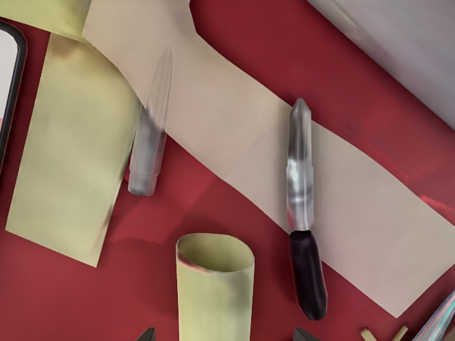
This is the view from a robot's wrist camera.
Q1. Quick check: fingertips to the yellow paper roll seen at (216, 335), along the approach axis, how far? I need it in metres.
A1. 0.015 metres

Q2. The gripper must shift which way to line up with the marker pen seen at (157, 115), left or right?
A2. left

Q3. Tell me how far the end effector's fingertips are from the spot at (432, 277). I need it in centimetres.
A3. 12.2 centimetres

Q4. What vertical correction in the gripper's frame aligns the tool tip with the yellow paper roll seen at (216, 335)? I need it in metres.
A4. down 0.010 metres

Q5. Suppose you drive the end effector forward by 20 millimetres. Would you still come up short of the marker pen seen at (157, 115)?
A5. yes

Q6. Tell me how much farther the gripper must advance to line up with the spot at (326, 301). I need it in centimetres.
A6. 3.5 centimetres

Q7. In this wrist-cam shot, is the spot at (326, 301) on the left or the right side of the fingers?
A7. right

